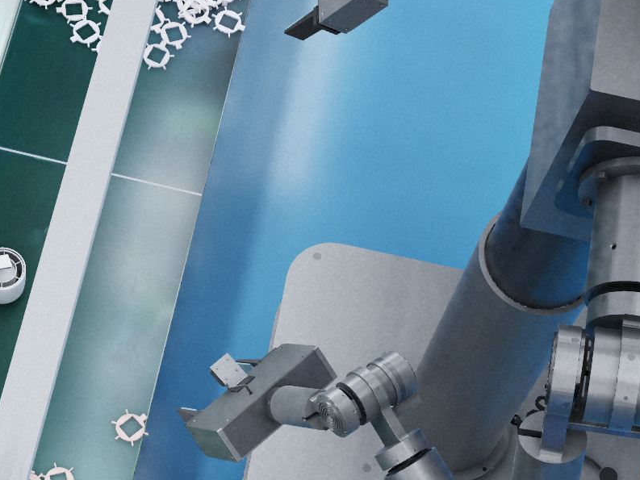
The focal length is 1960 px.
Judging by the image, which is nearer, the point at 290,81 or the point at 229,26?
the point at 229,26

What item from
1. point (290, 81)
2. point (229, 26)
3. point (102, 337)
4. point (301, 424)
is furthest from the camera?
point (290, 81)

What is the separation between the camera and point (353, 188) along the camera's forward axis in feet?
11.868

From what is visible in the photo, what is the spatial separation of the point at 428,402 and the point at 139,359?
45.0cm

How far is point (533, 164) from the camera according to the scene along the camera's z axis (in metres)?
2.092

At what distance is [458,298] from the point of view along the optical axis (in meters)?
2.552

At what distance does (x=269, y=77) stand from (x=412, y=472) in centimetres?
180.3

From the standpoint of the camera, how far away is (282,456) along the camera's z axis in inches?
115.54

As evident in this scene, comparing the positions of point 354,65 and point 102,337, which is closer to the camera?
point 102,337

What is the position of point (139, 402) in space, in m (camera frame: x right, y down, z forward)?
(-0.237, 0.213, 2.558)

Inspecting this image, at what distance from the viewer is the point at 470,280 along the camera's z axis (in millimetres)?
2485

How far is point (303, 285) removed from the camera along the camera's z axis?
306.3 cm

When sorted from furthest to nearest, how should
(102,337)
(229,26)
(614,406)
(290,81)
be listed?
(290,81)
(229,26)
(102,337)
(614,406)

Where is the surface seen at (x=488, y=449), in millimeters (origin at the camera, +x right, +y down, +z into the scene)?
(250, 311, 2904)

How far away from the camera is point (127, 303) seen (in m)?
2.617

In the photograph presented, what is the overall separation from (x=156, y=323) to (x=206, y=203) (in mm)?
969

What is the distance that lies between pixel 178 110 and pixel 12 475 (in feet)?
3.809

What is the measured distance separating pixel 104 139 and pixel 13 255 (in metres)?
0.792

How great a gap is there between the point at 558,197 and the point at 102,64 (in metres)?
0.469

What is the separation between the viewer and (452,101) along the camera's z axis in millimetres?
3728

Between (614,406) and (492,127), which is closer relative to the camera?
(614,406)

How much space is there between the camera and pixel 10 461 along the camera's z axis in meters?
1.668

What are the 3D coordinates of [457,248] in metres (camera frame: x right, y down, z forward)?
(0.251, 0.015, 3.592)
